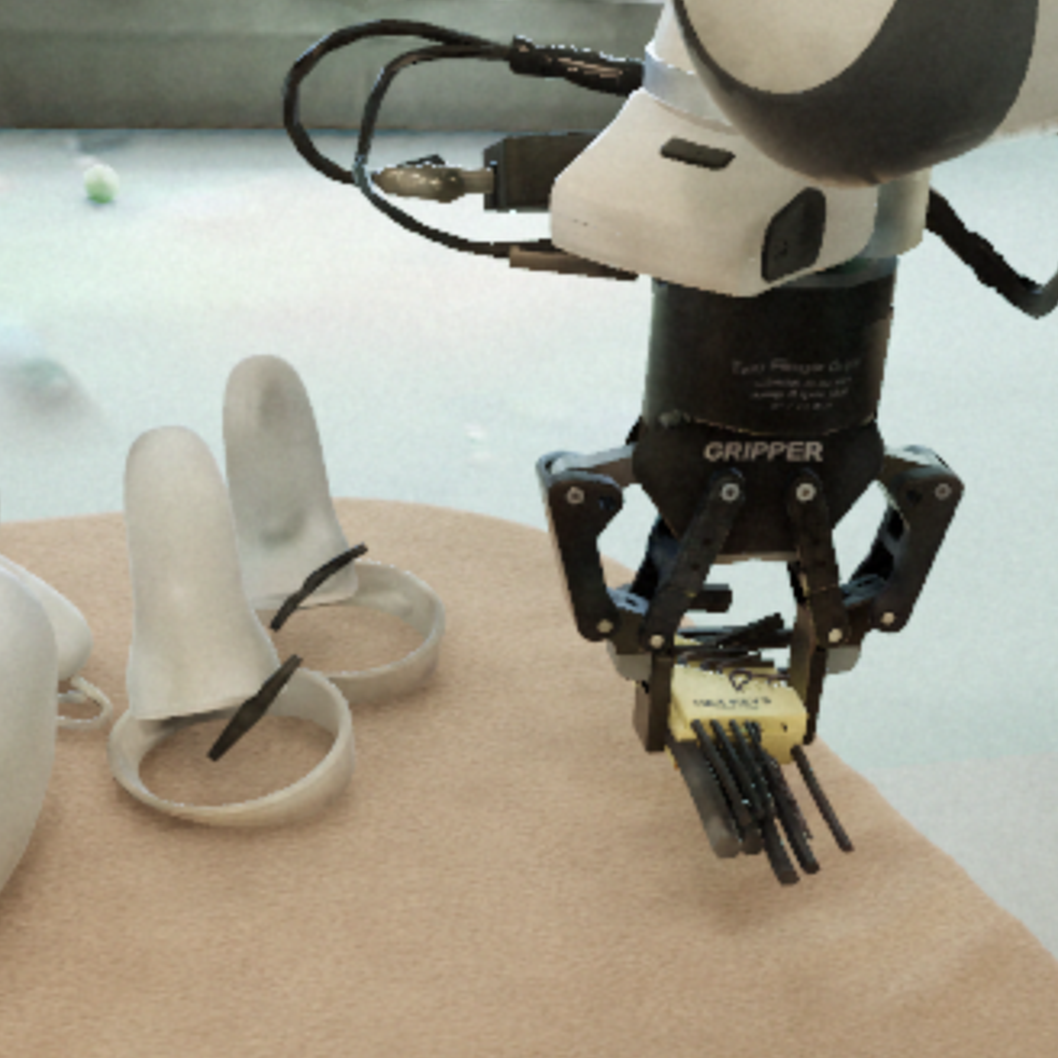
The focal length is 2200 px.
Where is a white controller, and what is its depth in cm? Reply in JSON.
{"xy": [191, 643], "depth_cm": 72.8}
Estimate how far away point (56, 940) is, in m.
0.688
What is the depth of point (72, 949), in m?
0.684
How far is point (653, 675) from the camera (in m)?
0.735
